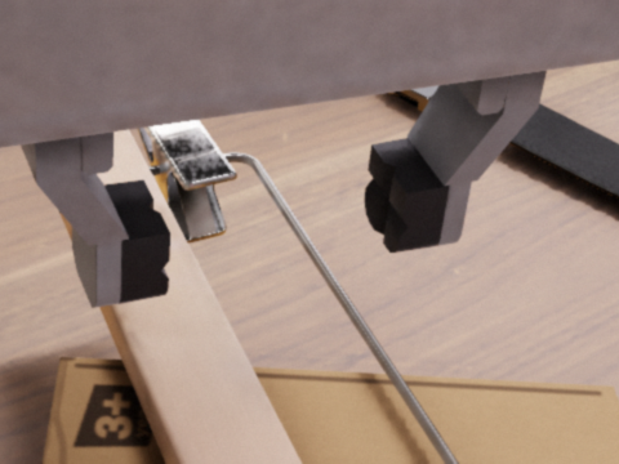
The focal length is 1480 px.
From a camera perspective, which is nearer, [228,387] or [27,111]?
[27,111]

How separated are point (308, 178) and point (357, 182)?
1.9 centimetres

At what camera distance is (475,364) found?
0.495 metres

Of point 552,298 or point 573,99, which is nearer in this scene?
point 552,298

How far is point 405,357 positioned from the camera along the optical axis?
1.624 feet

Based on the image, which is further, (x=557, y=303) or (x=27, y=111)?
(x=557, y=303)

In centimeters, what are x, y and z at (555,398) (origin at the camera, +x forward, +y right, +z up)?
(38.7, 6.4, -4.3)

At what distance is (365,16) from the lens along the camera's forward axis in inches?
9.87

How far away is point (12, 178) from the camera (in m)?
0.555

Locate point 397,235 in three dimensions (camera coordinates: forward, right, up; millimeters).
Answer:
(300, 18, -1)

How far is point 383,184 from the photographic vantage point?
30.4 centimetres

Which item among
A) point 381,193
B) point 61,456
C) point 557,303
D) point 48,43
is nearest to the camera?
point 48,43

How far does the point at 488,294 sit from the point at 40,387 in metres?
0.161

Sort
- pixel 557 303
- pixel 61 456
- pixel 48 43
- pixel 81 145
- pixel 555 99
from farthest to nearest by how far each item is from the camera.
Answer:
pixel 555 99
pixel 557 303
pixel 61 456
pixel 81 145
pixel 48 43

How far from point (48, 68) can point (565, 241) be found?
1.146ft

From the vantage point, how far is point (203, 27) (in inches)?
9.45

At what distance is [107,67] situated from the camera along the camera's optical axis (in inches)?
9.35

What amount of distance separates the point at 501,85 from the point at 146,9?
0.259 ft

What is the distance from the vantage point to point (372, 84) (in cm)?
26.1

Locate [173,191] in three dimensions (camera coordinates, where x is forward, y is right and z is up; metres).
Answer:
(0.449, -0.041, 0.012)

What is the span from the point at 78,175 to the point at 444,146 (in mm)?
79

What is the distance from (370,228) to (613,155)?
0.354ft

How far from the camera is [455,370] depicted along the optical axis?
492 millimetres
